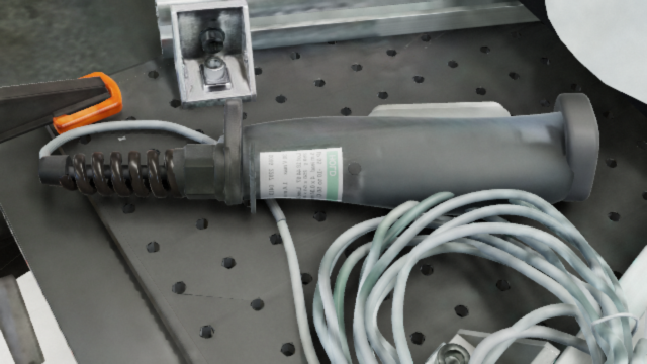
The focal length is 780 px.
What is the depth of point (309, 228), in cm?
36.7
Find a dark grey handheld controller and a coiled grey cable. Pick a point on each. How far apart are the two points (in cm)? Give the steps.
Dark grey handheld controller: at (420, 134), depth ≈ 35.5 cm
Coiled grey cable: at (586, 310), depth ≈ 28.9 cm
Difference in the image plane ≈ 8.8 cm
Depth difference = 35.5 - 28.9 = 6.6 cm
Total distance = √(difference in the image plane² + depth difference²) = √(8.8² + 6.6²) = 11.0 cm
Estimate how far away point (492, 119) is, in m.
0.361
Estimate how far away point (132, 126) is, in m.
0.392
